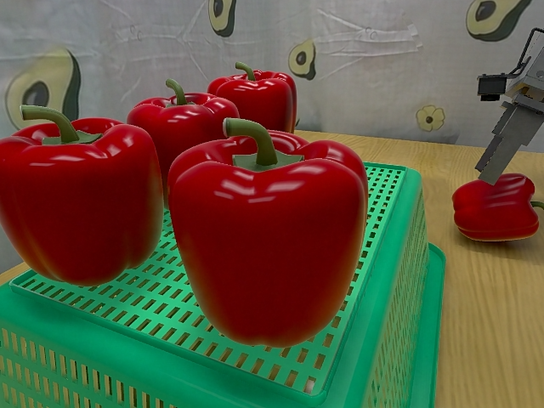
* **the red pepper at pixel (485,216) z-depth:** 15 in
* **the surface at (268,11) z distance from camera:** 30 in
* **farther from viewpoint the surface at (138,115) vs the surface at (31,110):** the surface at (138,115)
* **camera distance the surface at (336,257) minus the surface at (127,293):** -3 in
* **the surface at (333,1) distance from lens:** 29 in
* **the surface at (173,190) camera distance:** 5 in
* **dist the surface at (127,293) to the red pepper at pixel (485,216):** 14 in
